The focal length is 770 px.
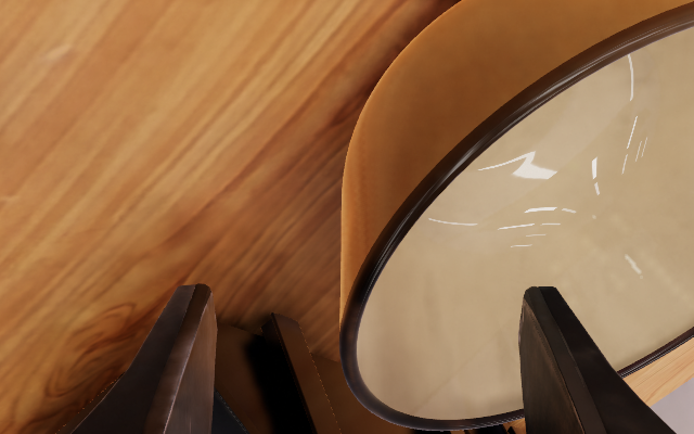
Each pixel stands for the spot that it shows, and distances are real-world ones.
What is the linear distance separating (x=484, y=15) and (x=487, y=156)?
0.231ft

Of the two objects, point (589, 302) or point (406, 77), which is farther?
point (589, 302)

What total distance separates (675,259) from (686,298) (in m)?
0.011

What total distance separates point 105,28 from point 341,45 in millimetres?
54

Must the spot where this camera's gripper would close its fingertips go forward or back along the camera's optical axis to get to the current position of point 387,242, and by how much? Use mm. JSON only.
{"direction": "back", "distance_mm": 25}

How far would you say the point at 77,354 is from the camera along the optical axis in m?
0.229

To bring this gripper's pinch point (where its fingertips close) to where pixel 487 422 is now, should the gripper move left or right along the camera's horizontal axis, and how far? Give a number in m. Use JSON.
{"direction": "right", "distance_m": 0.033}

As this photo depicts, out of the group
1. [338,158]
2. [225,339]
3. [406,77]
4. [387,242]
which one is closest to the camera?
[387,242]

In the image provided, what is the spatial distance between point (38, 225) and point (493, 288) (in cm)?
12.5

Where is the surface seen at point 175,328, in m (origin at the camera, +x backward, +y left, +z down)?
(-0.137, 0.031, 0.020)

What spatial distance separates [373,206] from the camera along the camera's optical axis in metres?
0.142

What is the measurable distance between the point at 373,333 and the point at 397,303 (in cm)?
2.0

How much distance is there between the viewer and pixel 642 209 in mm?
220

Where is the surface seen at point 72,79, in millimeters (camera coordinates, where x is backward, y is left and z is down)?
(-163, 58, -29)

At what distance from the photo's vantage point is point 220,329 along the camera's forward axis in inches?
9.21

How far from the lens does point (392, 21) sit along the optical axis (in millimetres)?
183

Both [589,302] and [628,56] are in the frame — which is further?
[589,302]

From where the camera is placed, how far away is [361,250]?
0.462 feet

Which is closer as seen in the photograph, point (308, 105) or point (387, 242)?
point (387, 242)

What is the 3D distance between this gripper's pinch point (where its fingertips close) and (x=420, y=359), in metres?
0.046

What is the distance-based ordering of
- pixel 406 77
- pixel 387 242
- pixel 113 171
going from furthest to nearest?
pixel 113 171 → pixel 406 77 → pixel 387 242

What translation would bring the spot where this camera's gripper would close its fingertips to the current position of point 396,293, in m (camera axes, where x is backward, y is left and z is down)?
(-0.044, -0.008, -0.006)

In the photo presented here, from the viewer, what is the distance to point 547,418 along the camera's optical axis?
0.447ft

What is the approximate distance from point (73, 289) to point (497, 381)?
119 millimetres

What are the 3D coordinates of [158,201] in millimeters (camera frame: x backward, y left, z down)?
(-197, 48, -4)

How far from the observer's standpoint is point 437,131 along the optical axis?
0.432 ft

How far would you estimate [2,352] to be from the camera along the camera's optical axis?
0.217 metres
